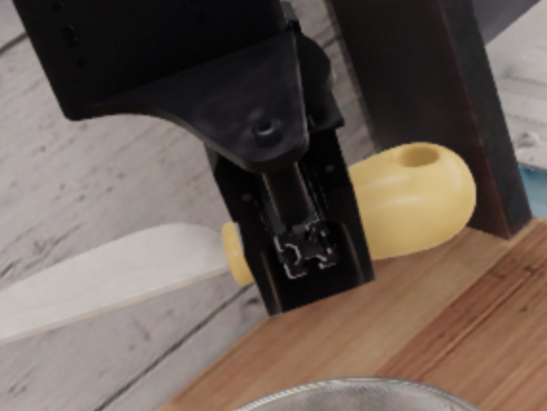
the surface at <271, 91> vs the knife @ <77, 287> farther:
the knife @ <77, 287>
viewer distance to the surface at <332, 277>:
312 mm
the surface at <2, 340> depth value:
324 mm
